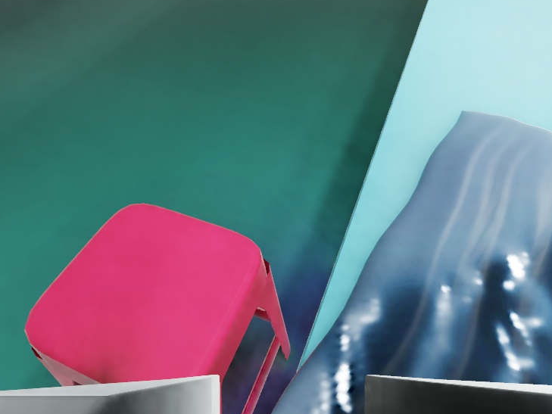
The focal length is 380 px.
1. Is the point at (369, 287) on the left or right of the gripper as seen in the photo?
right
2. Is the point at (461, 115) on the left or right of the gripper as seen in the photo?
right
3. Is the point at (460, 377) on the left or right of the gripper as seen in the photo?
right
4. What up/down adjustment of the end effector, in its own frame, centers it on the point at (369, 287), in cm? Just the number. Use signs: + is up.
+0.9
